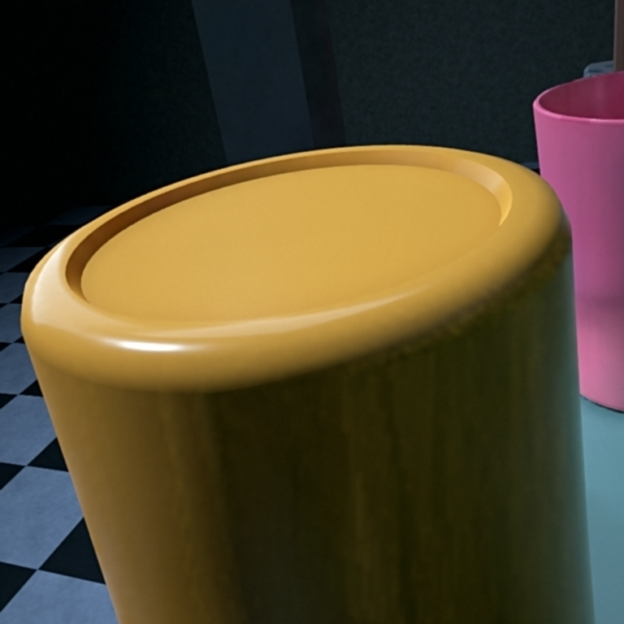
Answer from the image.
How far is the spot at (261,147) from me, looking through this camera, in millimetres? Number only.
369
How far does the spot at (228,275) lie from the point of view of this shot, in millimetres? Number only.
63
Estimate depth: the spot at (595,348). Measure in millimetres. Number only.
253
